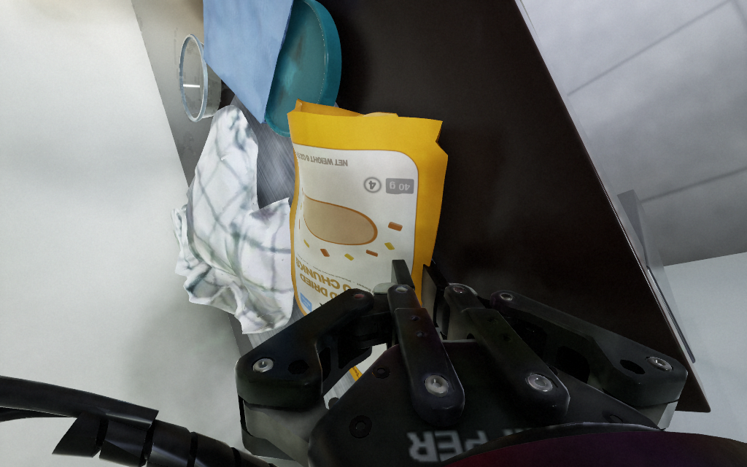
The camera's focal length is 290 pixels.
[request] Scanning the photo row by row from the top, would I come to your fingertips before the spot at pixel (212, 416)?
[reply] Yes
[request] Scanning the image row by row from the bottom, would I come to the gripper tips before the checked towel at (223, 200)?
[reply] Yes
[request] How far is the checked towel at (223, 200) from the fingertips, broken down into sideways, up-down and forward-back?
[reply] Left: 16.1cm, up: 2.7cm and forward: 12.9cm
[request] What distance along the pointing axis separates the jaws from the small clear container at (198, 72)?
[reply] 27.9cm
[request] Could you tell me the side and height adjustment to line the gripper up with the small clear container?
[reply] Left: 23.9cm and up: 17.5cm
